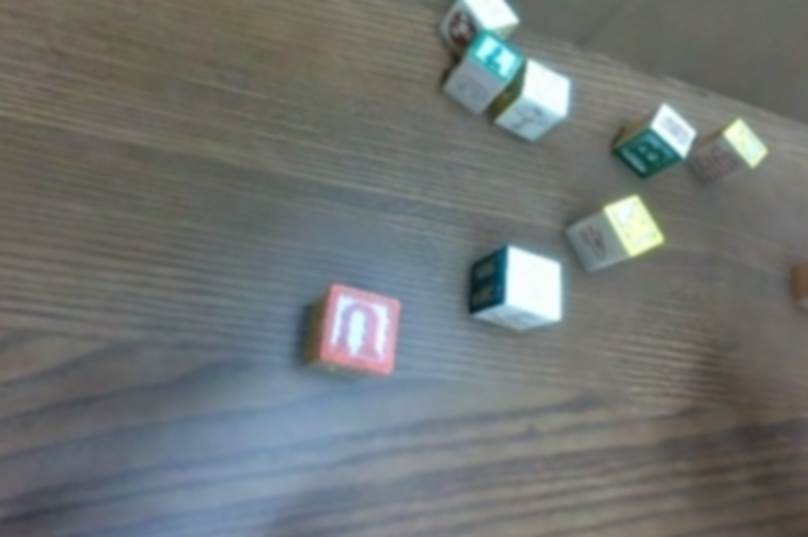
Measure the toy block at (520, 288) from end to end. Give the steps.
Real size ≈ 4.1 cm
Edges: (471, 284), (559, 292)
Size in the image = sqrt((559 - 471)^2 + (292 - 284)^2) = 88 px
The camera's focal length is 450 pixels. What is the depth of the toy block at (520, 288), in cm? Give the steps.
Distance = focal length * real size / size in the image = 450 * 4.1 / 88 = 21.0 cm
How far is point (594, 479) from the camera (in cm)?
21.7
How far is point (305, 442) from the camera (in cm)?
18.3
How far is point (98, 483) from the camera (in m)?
0.16
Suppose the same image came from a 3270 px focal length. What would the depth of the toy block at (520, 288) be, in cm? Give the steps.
Distance = focal length * real size / size in the image = 3270 * 4.1 / 88 = 152.4 cm
